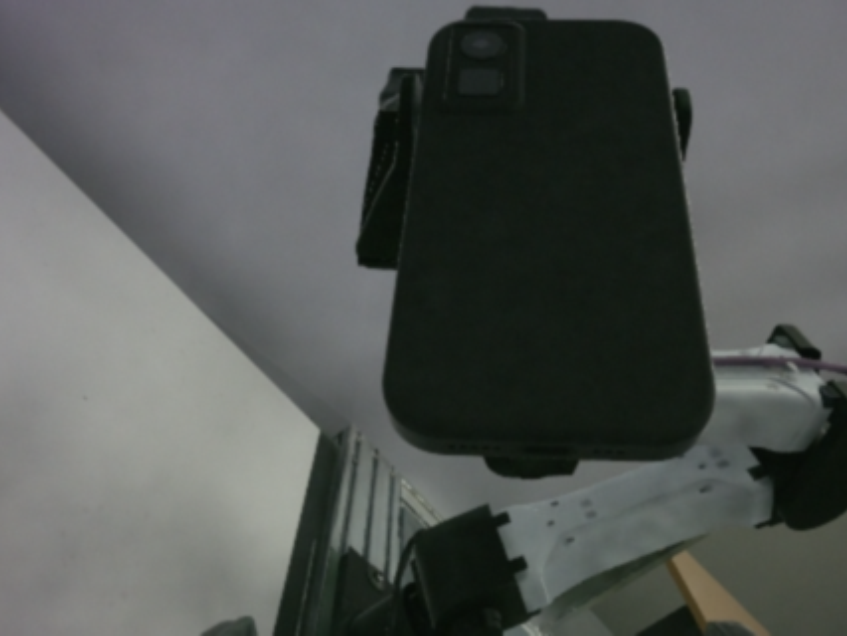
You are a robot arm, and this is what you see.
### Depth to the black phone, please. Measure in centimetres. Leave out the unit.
18.9

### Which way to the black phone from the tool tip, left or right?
right

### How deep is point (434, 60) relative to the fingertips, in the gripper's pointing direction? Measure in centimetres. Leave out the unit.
16.8

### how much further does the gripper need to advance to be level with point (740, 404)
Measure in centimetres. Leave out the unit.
28.1

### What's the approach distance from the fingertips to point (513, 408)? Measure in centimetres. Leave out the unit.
5.2

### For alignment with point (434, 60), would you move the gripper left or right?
left

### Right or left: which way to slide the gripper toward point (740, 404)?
right

